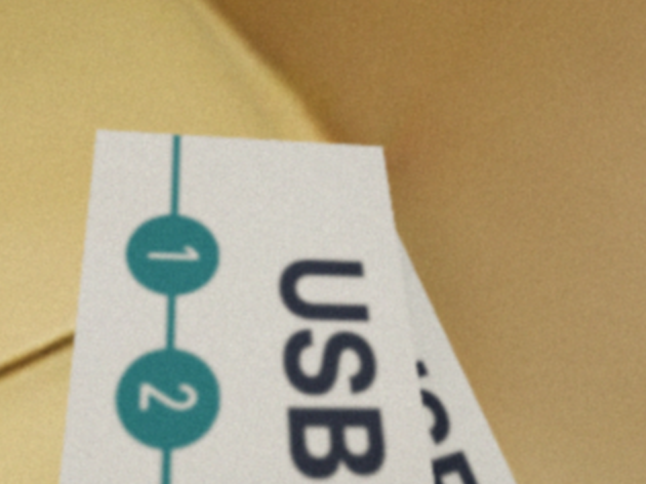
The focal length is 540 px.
Prompt: Please tell me the depth of the spot at pixel <485, 60> as seen from the camera.
Response: That's 122 mm.

Prompt: How much farther from the viewer is the spot at pixel <60, 193> than the spot at pixel <495, 464>?
Response: My estimate is 46 mm.

Prompt: depth from camera for the spot at pixel <202, 337>
Response: The depth is 103 mm.

Prompt: Distance, the spot at pixel <54, 220> to the spot at pixel <202, 337>?
Response: Estimated: 92 mm.

